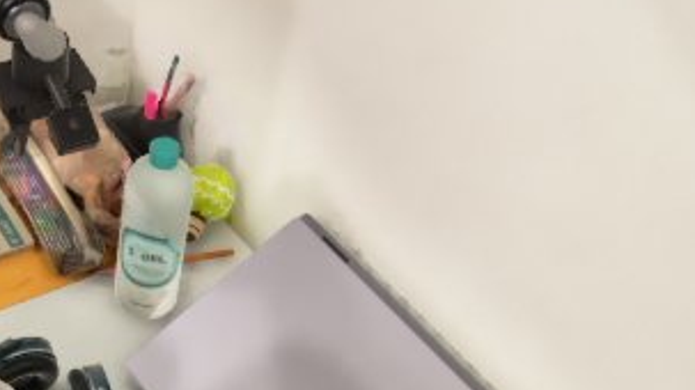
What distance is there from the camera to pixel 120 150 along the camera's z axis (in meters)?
1.441

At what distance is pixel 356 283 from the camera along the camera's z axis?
4.371 ft

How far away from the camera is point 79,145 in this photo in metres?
1.299

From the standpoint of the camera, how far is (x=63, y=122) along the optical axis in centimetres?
129.8

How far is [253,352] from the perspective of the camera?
51.92 inches

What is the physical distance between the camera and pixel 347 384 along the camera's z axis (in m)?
1.284

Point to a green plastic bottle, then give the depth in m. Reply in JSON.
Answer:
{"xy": [150, 225], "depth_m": 1.312}

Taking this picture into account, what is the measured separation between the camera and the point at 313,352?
130.7 centimetres

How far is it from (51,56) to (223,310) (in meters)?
0.301

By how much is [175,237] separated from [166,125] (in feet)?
0.671

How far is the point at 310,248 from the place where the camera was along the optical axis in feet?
4.463

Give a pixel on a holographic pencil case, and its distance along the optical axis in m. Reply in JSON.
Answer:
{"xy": [60, 242], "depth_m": 1.424}

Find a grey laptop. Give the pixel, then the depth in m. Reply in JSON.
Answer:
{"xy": [340, 379], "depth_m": 1.288}

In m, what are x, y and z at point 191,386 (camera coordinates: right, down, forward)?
(-0.150, 0.184, 1.314)

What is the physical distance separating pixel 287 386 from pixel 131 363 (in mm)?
162

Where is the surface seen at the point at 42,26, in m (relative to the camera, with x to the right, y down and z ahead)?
(-0.288, -0.159, 1.268)
